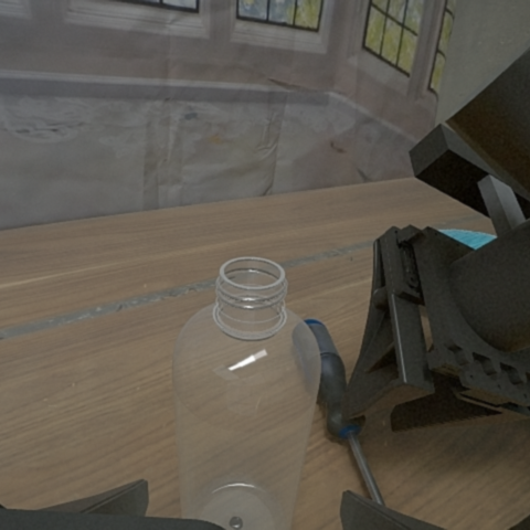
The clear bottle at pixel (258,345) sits six centimetres from the gripper's fingertips.
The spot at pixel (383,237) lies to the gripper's right.
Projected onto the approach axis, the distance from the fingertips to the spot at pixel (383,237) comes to thirteen centimetres.
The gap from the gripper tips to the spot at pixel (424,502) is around sixteen centimetres.
